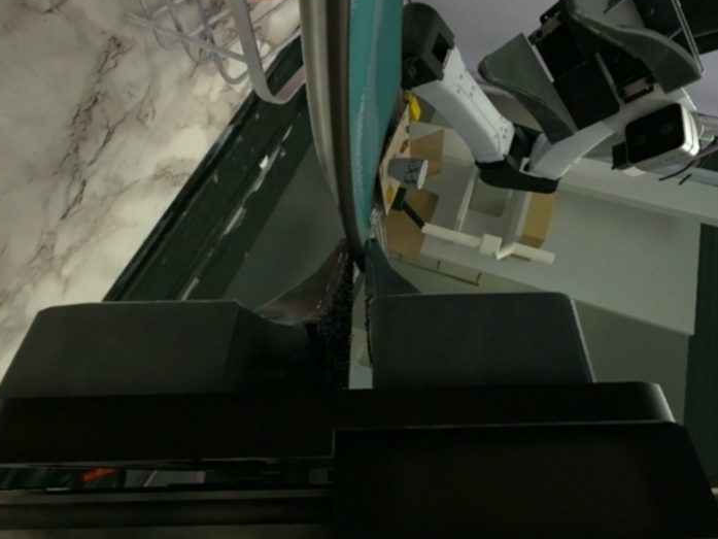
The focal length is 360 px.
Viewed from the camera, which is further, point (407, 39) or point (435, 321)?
point (407, 39)

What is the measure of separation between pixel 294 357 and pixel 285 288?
0.555 meters

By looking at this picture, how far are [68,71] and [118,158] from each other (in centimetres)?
6.1

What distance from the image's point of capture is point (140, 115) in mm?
281

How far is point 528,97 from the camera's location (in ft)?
0.977

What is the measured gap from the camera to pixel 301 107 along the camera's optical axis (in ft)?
1.574

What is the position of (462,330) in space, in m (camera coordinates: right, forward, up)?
(0.010, 0.036, -0.006)

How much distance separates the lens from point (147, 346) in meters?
0.036

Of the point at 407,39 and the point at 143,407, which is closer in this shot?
the point at 143,407

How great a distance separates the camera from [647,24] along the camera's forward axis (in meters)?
0.248

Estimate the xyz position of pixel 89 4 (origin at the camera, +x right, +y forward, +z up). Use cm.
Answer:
(-16.5, 22.7, 16.2)

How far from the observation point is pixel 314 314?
75 mm

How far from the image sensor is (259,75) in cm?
21.5

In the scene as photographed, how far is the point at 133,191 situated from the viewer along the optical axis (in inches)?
11.61

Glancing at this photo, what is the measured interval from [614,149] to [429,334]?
38.7 centimetres

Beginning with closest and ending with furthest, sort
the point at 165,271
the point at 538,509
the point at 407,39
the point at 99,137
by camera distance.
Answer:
the point at 538,509 → the point at 99,137 → the point at 165,271 → the point at 407,39

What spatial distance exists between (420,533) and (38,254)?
0.307 meters
